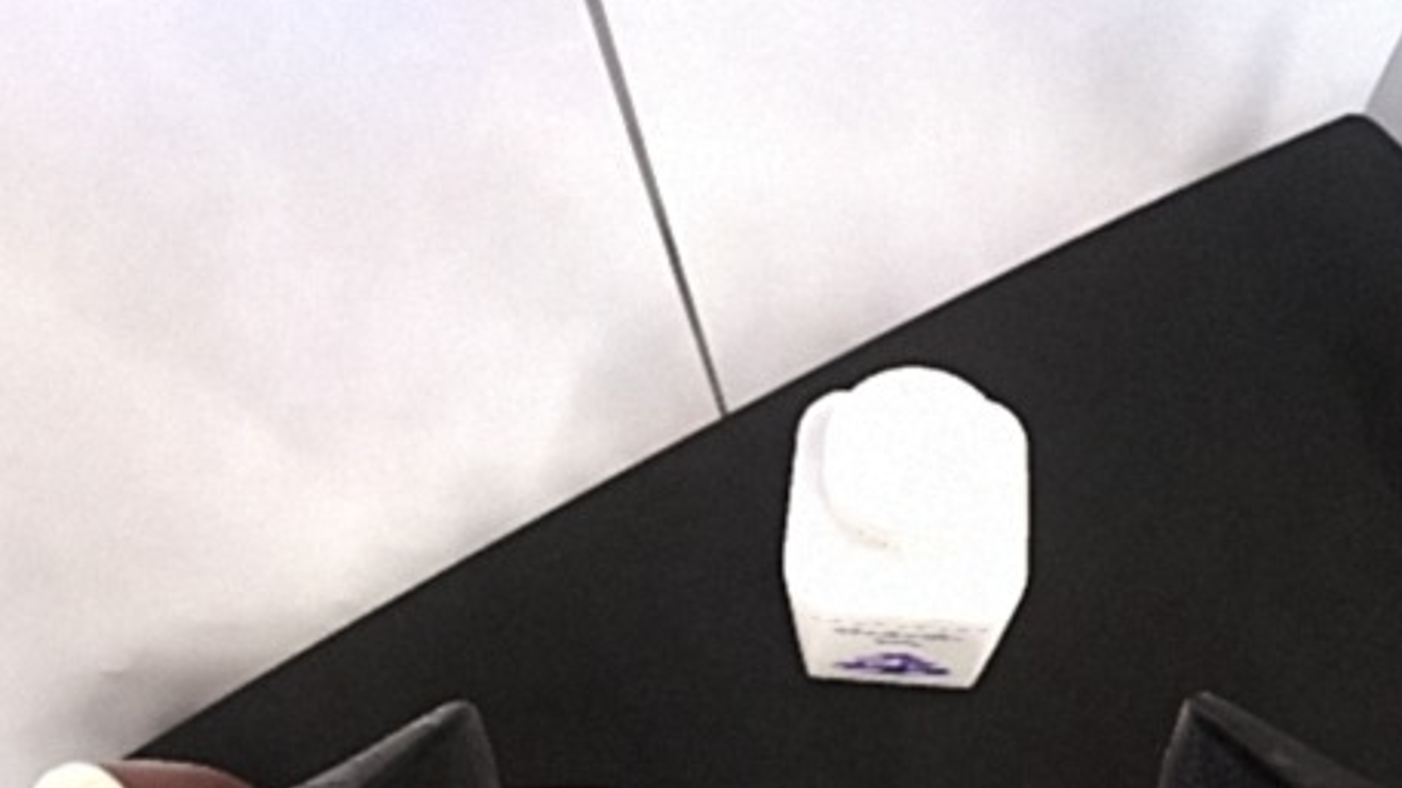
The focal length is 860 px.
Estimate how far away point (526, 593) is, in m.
0.301
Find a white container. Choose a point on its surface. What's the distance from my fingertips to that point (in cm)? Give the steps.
Where the fingertips would meet: at (830, 769), depth ≈ 11.6 cm
White container: at (940, 510), depth ≈ 16.6 cm
Ahead = object depth - fingertip depth = 16.6 - 11.6 = 5.0 cm
Right of the fingertips ≈ 2.4 cm
Down from the fingertips ≈ -3.6 cm
Total distance = √(ahead² + right² + down²) = √(5.0² + 2.4² + (-3.6)²) = 6.6 cm
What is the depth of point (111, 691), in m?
0.250
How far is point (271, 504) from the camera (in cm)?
22.7
